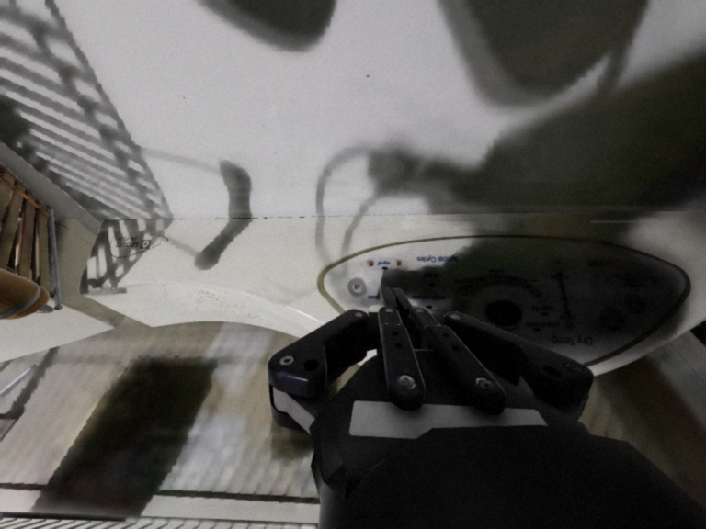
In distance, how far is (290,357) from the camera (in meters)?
0.082

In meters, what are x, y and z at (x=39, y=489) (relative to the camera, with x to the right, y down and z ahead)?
(-0.565, 0.407, 0.383)

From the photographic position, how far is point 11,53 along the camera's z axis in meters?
0.136

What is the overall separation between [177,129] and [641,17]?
0.310m

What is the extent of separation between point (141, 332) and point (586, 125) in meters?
0.883

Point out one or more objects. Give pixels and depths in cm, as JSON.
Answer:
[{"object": "slatted basket", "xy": [18, 293], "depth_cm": 11.5}]

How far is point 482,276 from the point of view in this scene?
8.35 inches

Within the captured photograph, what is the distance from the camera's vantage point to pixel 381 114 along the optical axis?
0.525ft

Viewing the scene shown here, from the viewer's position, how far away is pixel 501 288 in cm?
20.9

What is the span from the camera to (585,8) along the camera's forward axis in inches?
4.67

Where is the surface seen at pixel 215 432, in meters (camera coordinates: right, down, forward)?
(-0.268, 0.327, 0.413)

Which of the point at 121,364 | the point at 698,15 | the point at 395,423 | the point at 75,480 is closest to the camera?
the point at 395,423

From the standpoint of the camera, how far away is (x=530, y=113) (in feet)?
0.519

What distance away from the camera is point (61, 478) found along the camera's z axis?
0.389 m

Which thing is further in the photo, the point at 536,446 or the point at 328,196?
the point at 328,196

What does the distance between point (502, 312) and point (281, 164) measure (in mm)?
250

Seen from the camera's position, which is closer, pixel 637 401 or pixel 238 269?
pixel 238 269

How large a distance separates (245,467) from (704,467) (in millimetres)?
749
